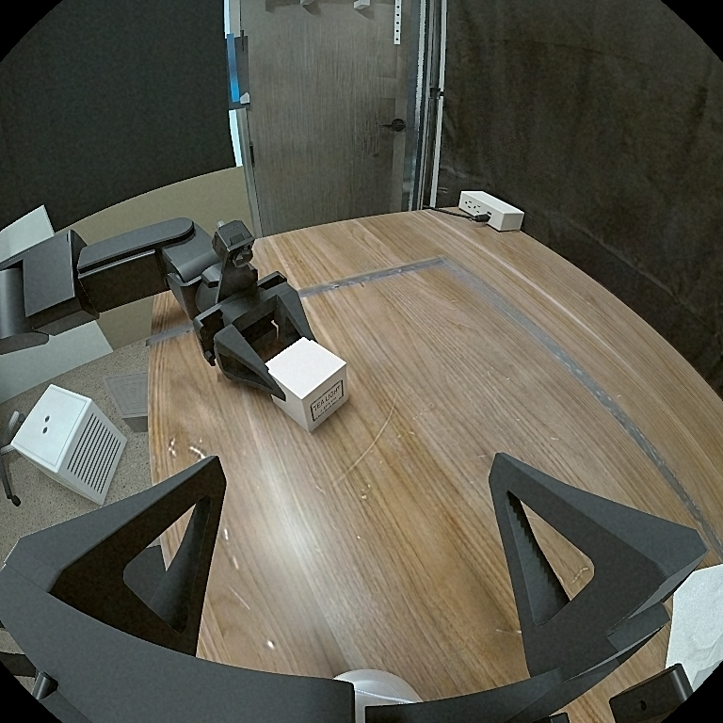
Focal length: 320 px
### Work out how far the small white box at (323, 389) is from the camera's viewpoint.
10.3 in

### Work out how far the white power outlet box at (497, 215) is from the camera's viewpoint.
22.9 in

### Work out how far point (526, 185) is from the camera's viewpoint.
21.9 in

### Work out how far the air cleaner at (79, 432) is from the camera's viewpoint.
34.6 in

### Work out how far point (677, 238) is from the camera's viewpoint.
12.1 in

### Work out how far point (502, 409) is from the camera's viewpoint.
11.7 in

